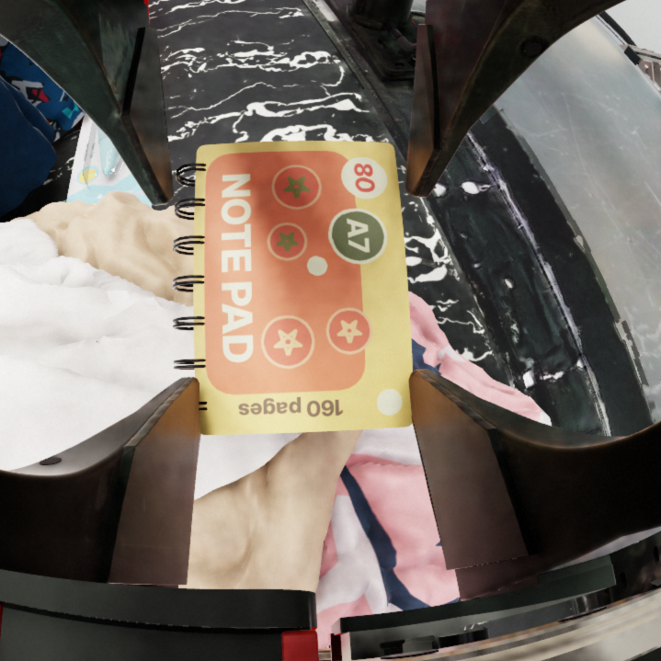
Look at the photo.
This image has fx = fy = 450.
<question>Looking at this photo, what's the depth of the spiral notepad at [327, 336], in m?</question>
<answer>0.152 m or so.</answer>
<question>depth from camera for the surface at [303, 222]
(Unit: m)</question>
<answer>0.155 m or so.</answer>
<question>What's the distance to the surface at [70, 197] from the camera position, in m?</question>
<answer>About 0.305 m from the camera.</answer>
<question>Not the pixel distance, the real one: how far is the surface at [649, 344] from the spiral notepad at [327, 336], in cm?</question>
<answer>About 33.5 cm, straight-line.</answer>
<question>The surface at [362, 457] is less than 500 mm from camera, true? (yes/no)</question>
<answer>Yes.</answer>
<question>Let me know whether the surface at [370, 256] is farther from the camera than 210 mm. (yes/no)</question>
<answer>No.</answer>
